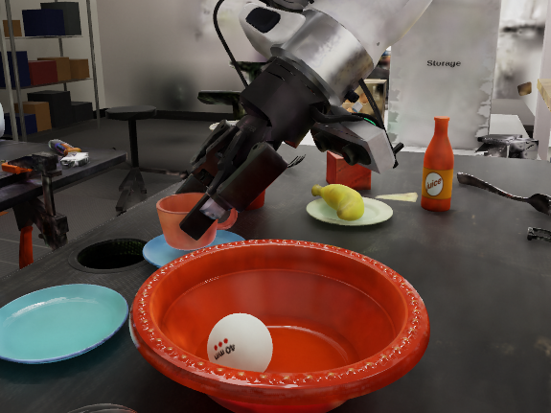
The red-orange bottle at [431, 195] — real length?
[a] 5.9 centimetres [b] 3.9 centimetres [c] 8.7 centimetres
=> c
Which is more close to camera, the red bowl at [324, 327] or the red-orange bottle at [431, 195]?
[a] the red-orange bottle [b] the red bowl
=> b
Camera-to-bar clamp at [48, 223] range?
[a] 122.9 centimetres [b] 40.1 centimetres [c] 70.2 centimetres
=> c
